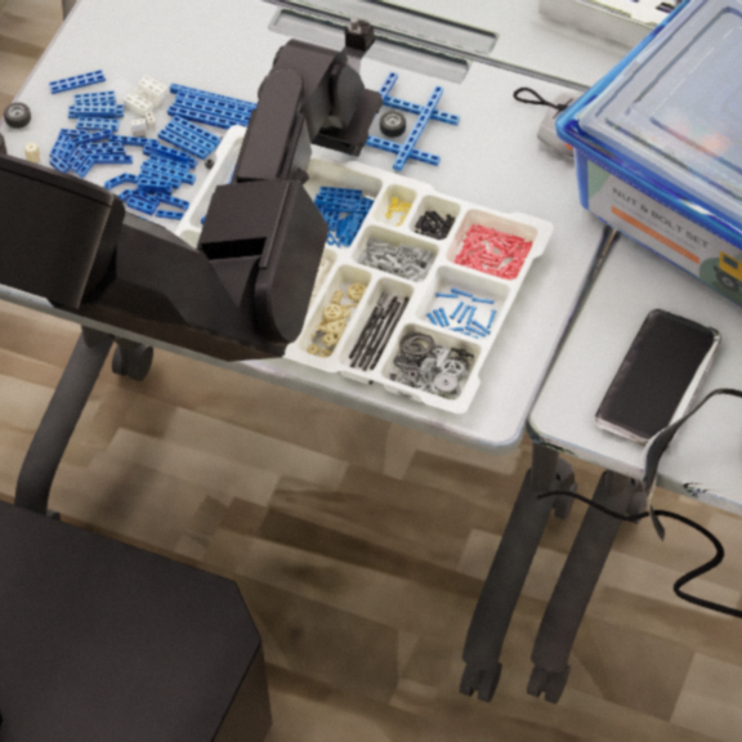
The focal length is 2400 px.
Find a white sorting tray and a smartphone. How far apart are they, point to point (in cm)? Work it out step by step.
White sorting tray: pixel (376, 178), depth ≈ 264.6 cm
Smartphone: pixel (633, 415), depth ≈ 248.3 cm
Difference in the image plane ≈ 37.4 cm
Depth difference = 264.6 − 248.3 = 16.3 cm
Total distance = √(difference in the image plane² + depth difference²) = √(37.4² + 16.3²) = 40.8 cm
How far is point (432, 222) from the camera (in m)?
2.64
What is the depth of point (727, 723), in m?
2.99
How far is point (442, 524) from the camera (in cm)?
315.3
